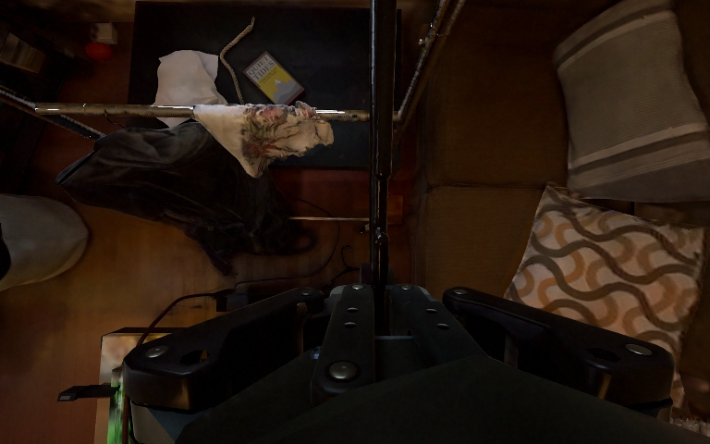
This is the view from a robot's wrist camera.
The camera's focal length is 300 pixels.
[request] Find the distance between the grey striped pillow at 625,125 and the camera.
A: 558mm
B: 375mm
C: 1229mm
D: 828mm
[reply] D: 828mm
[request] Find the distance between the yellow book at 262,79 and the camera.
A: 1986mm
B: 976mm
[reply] B: 976mm
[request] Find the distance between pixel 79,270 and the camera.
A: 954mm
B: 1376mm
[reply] B: 1376mm
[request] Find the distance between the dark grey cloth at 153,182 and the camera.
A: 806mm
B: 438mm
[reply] A: 806mm
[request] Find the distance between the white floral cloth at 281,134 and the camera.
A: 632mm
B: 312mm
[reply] A: 632mm
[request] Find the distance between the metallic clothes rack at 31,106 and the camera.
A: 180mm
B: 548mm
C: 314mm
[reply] B: 548mm
